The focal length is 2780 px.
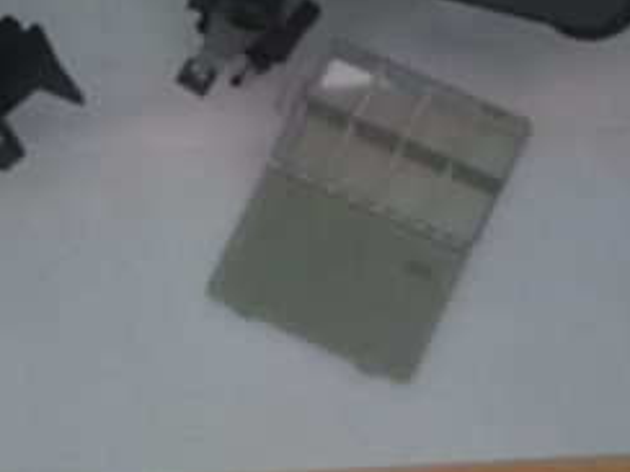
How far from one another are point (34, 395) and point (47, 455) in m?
0.055

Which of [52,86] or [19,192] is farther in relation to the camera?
[19,192]

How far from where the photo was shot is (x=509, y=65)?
252.3cm

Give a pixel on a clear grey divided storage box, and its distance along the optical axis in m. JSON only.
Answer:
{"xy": [373, 261], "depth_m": 2.432}

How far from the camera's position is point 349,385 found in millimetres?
2410

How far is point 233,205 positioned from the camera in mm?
2470

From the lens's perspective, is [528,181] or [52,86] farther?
[528,181]

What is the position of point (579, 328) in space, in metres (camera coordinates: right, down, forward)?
(0.230, 0.081, 2.432)

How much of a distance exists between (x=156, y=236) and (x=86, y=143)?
0.361 ft

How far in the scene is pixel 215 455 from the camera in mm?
2386

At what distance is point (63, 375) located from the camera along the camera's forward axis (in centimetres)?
241.0

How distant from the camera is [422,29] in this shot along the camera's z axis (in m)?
2.535

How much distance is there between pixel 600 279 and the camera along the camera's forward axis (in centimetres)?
244.9

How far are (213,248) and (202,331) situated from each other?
78 millimetres

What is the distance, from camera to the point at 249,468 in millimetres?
2382

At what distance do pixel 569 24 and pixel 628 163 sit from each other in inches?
10.29

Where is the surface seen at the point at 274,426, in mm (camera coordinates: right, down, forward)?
(-34, 164, 2396)
